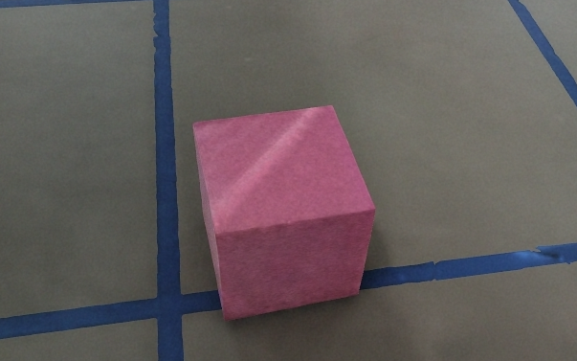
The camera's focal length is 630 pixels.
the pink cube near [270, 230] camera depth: 22.6 centimetres.
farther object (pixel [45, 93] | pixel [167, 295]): Pixel [45, 93].
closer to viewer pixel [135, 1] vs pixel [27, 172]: Pixel [27, 172].
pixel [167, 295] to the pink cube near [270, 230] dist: 7.3 centimetres.
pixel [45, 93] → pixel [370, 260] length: 20.5 centimetres.
